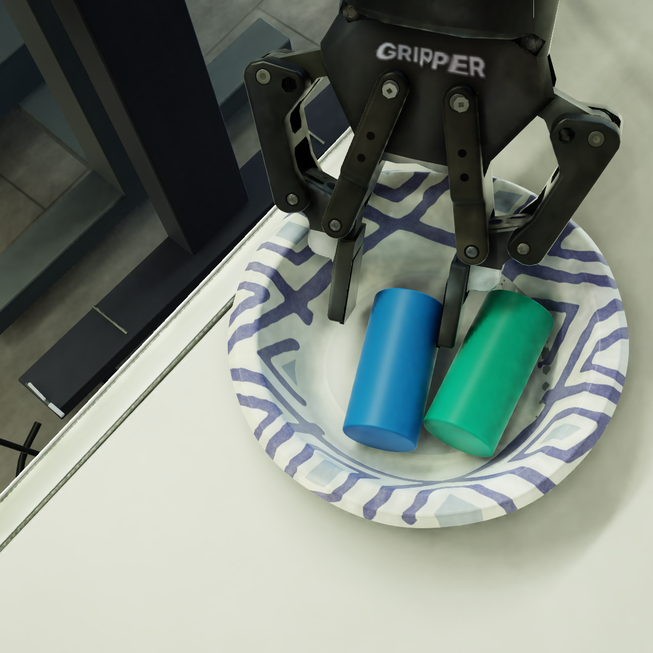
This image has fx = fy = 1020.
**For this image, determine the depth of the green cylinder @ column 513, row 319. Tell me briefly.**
Its depth is about 0.401 m.

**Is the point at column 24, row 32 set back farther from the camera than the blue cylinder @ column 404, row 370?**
yes

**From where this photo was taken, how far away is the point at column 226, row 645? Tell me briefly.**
Around 0.393 m.

